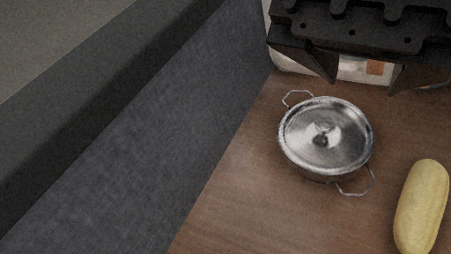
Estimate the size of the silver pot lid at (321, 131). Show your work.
True size ≈ 9.4 cm
Edges: (295, 104), (358, 168)
Apparent size = sqrt((358 - 295)^2 + (168 - 104)^2) = 90 px
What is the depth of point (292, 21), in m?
0.131
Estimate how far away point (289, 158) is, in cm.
28.4
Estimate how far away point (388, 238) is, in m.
0.254
